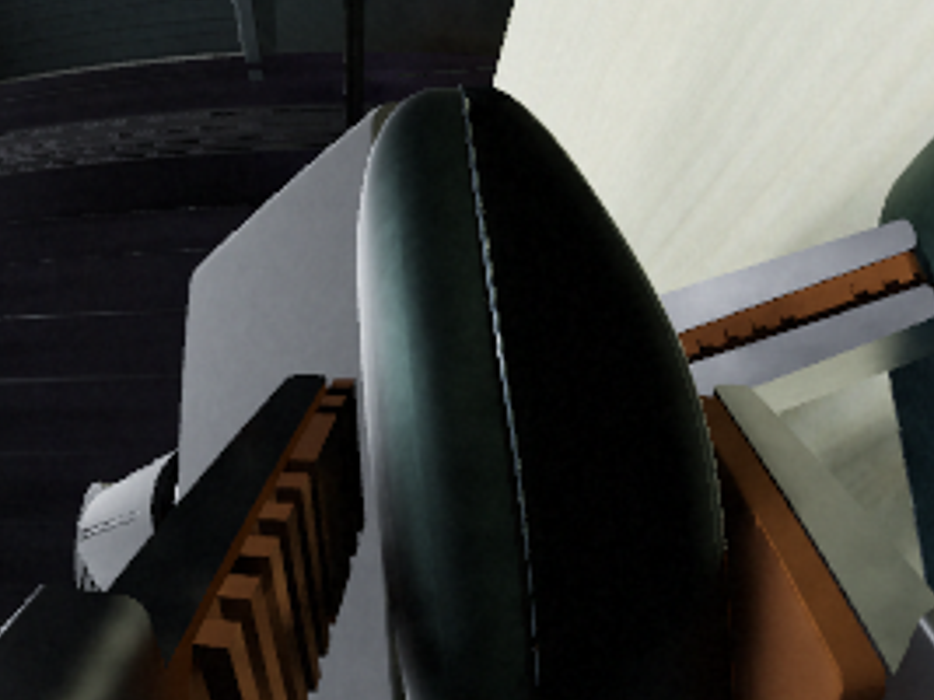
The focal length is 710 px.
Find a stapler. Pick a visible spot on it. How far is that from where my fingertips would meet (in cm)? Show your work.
Where the fingertips would meet: at (519, 454), depth ≈ 6.9 cm
Stapler: at (519, 673), depth ≈ 4.2 cm
Ahead = object depth − fingertip depth = 4.2 − 6.9 = -2.7 cm
Right of the fingertips ≈ -0.1 cm
Down from the fingertips ≈ 1.2 cm
Straight-line distance = √(ahead² + right² + down²) = √((-2.7)² + (-0.1)² + 1.2²) = 3.0 cm
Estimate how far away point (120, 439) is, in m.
1.517
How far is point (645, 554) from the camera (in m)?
0.044
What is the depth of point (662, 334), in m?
0.048
